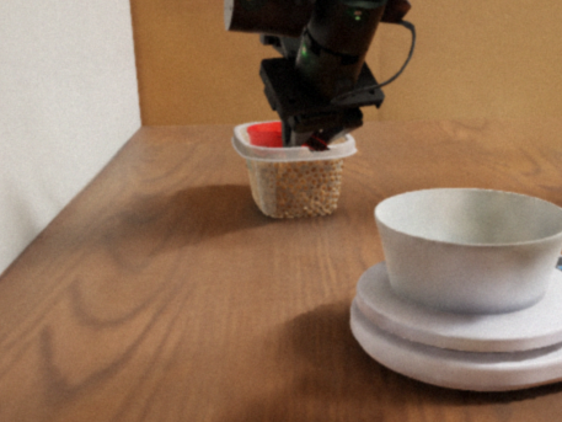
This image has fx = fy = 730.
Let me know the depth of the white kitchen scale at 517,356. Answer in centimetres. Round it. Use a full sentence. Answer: The white kitchen scale at 517,356 appears at a camera distance of 40 cm.
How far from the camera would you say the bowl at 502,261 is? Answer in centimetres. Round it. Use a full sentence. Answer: The z-distance from the camera to the bowl at 502,261 is 40 cm.
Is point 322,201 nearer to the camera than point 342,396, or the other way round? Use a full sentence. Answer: From the camera's viewpoint, the closer of point 342,396 and point 322,201 is point 342,396.
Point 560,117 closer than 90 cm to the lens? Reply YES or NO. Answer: NO
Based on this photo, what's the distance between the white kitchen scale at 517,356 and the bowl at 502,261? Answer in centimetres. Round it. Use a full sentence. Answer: The distance from the white kitchen scale at 517,356 to the bowl at 502,261 is 5 cm.
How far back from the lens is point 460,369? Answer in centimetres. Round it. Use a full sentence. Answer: In this image, the depth of point 460,369 is roughly 40 cm.
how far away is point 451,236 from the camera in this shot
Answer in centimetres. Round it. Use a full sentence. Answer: Point 451,236 lies at roughly 51 cm from the camera.
